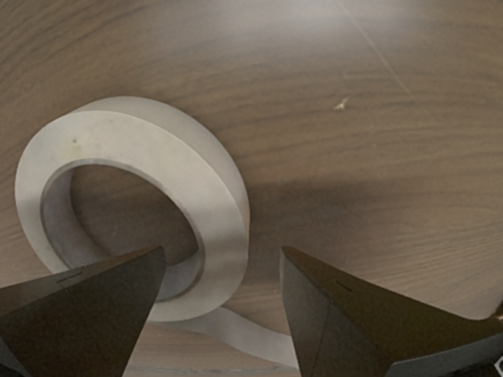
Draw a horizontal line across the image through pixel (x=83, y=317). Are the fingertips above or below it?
Above.

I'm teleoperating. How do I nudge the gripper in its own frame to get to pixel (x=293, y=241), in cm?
Right by 3.2 centimeters, then down by 1.1 centimeters, then forward by 3.0 centimeters.

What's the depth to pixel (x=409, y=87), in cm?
8.5 centimeters.

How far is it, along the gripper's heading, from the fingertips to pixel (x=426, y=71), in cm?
1.4 centimeters.

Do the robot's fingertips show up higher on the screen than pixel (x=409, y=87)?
No.

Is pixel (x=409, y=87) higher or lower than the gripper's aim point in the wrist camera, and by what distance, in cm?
Up by 6.6 centimeters.

